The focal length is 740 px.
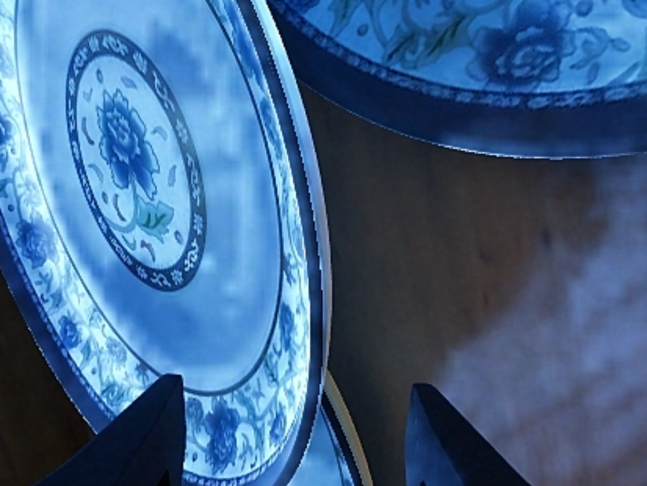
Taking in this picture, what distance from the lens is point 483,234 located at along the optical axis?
0.142 metres

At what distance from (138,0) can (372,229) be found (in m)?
0.072

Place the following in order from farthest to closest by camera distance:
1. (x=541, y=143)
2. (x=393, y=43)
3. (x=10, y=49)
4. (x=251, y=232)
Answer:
1. (x=10, y=49)
2. (x=251, y=232)
3. (x=393, y=43)
4. (x=541, y=143)

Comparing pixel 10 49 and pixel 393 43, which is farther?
pixel 10 49

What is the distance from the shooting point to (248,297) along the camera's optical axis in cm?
16.4

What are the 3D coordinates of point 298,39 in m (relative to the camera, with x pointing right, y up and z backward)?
(-0.005, 0.036, -0.133)

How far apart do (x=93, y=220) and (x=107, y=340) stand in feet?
0.131

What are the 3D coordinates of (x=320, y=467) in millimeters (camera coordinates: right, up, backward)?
(-1, -61, -201)

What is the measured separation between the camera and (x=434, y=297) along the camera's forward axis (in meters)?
0.156

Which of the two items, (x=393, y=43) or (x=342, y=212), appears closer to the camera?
(x=393, y=43)

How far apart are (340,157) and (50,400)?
0.237 meters

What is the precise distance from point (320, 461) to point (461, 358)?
6.3 cm

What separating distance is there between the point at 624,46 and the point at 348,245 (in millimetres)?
84

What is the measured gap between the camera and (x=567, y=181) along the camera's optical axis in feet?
0.412

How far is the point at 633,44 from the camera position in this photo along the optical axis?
0.097 m

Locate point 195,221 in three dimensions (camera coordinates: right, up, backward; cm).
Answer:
(-3.0, 0.5, -17.1)

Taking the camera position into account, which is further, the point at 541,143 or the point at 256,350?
the point at 256,350

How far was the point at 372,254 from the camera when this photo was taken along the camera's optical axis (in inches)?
6.54

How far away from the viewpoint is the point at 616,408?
13.3 centimetres

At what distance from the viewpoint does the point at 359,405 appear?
188 millimetres

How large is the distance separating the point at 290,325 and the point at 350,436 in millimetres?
34

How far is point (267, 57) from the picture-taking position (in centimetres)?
10.8

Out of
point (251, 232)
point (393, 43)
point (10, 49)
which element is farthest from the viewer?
point (10, 49)
